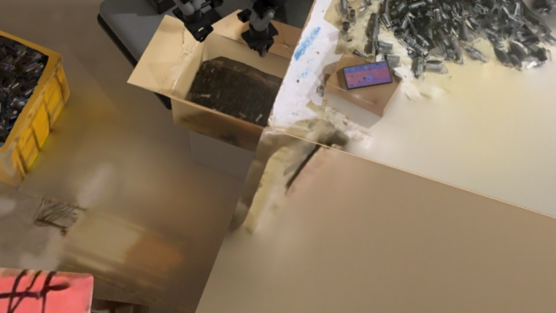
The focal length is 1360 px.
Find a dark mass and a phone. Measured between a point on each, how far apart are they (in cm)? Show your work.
Dark mass: at (258, 83), depth ≈ 465.0 cm
Phone: at (351, 74), depth ≈ 410.0 cm
Gap across the image ≈ 24.9 cm
Depth gap = 465.0 - 410.0 = 55.0 cm
Total distance = sqrt(gap across the image^2 + depth gap^2) = sqrt(24.9^2 + 55.0^2) = 60.4 cm
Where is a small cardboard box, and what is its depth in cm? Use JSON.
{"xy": [384, 94], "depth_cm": 407.9}
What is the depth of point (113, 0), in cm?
503.0
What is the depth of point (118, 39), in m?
5.059
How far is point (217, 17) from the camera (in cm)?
496.5
